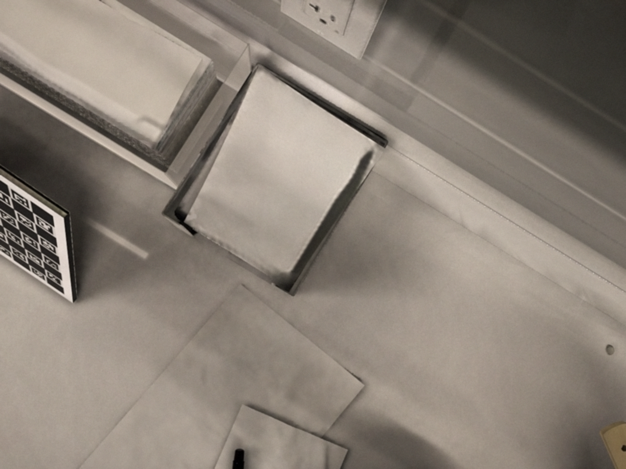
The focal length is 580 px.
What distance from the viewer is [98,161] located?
2.018 ft

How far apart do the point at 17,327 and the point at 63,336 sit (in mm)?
48

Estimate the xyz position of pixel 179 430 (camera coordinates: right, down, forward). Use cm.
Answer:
(-13.9, 20.4, 60.1)

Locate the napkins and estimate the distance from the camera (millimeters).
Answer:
[257,207], 534 millimeters

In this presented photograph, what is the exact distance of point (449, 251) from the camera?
0.640 m

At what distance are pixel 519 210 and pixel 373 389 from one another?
24.3cm

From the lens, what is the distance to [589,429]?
0.639 m

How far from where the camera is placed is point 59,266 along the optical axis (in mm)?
525

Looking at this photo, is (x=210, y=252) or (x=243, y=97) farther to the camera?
(x=210, y=252)

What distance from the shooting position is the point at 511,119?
40.0 centimetres

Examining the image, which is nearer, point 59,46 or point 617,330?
point 59,46

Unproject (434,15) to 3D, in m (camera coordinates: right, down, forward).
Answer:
(0.071, -0.128, 0.336)

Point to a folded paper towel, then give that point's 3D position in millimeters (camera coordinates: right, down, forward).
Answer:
[105, 71], at (-177, -140, 491)

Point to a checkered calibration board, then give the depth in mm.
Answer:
(49,244), 490 mm

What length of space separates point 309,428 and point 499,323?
23.8 cm

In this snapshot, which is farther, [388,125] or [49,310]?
[49,310]

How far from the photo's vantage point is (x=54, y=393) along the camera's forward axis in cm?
59.5

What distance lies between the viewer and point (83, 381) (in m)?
0.598

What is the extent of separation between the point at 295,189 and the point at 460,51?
0.716 ft

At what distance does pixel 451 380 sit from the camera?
63.0 centimetres
